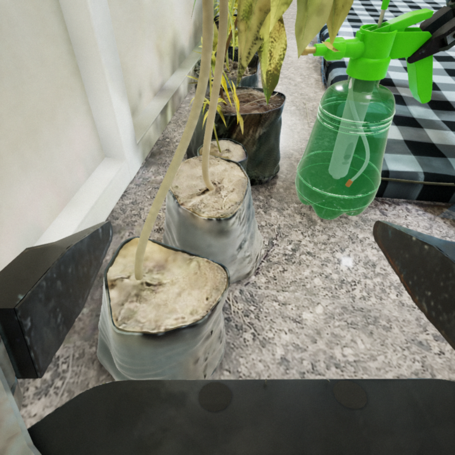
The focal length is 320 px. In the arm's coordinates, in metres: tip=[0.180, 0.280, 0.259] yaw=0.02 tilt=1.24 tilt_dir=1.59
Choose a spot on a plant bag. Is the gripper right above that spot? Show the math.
Plant bag: at (156, 326)
Where the gripper would land: (232, 401)
Offset right in the picture: about -0.054 m
Offset up in the picture: about 0.012 m
Picture right, in the arm's axes = (cos(yaw), sin(yaw)) = (cos(0.02), sin(0.02)) = (1.000, 0.020)
Picture up, in the arm's axes = (-sin(yaw), cos(yaw)) = (-0.020, 1.000)
Move = offset right * picture right + offset up * picture up = -0.054 * (1.000, 0.020) + 0.012 * (-0.020, 1.000) = (-0.054, 0.011) m
New position = tip + move = (0.180, 0.280) + (-0.054, 0.011) = (0.126, 0.291) m
Distance to move = sqrt((-0.054)^2 + 0.011^2) = 0.055 m
Lined up (within 0.02 m)? 0.055 >= 0.02, so no
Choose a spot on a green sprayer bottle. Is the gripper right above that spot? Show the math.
Green sprayer bottle: at (356, 127)
Where the gripper would land: (232, 401)
Offset right in the picture: about 0.145 m
Offset up in the picture: about 0.234 m
Picture right, in the arm's axes = (cos(yaw), sin(yaw)) = (cos(0.02), sin(0.02)) = (1.000, 0.020)
Picture up, in the arm's axes = (-sin(yaw), cos(yaw)) = (-0.020, 1.000)
Move = offset right * picture right + offset up * picture up = 0.145 * (1.000, 0.020) + 0.234 * (-0.020, 1.000) = (0.140, 0.237) m
New position = tip + move = (0.180, 0.280) + (0.140, 0.237) = (0.320, 0.517) m
Distance to move = sqrt(0.140^2 + 0.237^2) = 0.275 m
Lined up (within 0.02 m)? 0.275 >= 0.02, so no
